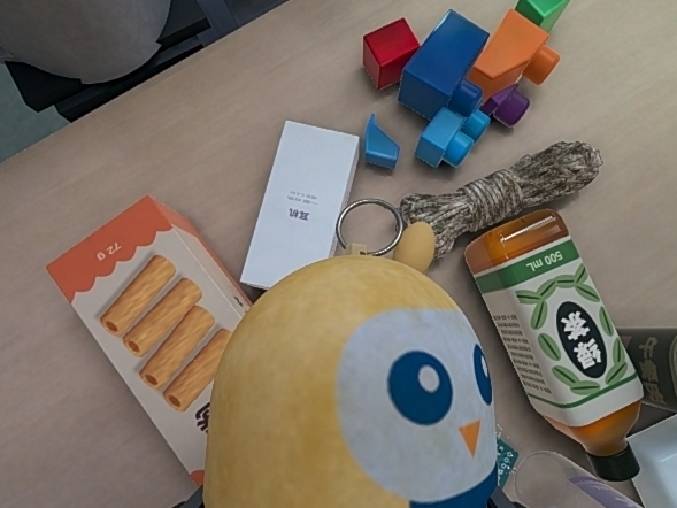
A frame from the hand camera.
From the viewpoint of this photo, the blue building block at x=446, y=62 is 11.4 inches away.
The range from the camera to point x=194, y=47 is 13.8 inches.
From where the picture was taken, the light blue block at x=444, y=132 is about 11.3 inches away.
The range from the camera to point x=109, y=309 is 9.7 inches.
